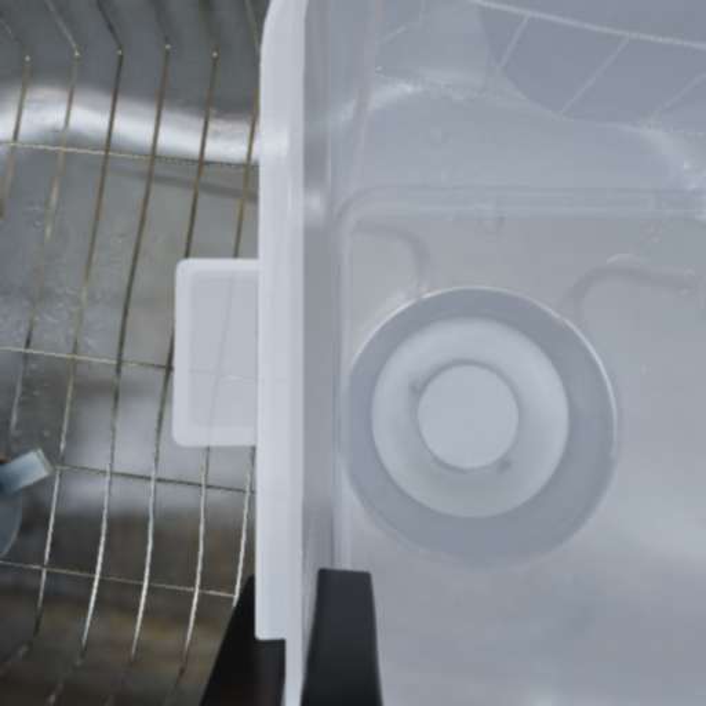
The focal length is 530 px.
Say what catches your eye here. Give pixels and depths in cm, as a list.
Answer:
- wire dish rack (99, 557): 26.6 cm

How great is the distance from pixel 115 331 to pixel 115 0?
7.40 inches

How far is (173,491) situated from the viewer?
1.142 ft

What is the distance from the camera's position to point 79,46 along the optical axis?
0.310m

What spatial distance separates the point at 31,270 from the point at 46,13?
0.152m

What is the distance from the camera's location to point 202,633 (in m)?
0.333

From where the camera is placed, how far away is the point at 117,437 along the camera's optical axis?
1.142 ft

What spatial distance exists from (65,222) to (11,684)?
276 millimetres

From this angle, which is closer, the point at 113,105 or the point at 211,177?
the point at 113,105

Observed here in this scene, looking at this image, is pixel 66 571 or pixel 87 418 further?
pixel 87 418

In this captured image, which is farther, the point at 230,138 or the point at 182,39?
the point at 230,138

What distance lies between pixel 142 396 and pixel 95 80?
0.203 metres

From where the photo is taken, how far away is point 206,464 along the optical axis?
27.0 centimetres

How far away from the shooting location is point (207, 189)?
362mm

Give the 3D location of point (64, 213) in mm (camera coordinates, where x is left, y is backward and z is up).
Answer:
(193, -356, 94)

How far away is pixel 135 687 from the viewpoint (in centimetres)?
30.5

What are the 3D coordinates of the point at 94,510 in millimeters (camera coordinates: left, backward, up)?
(166, -343, -102)

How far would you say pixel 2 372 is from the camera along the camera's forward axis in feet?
1.133
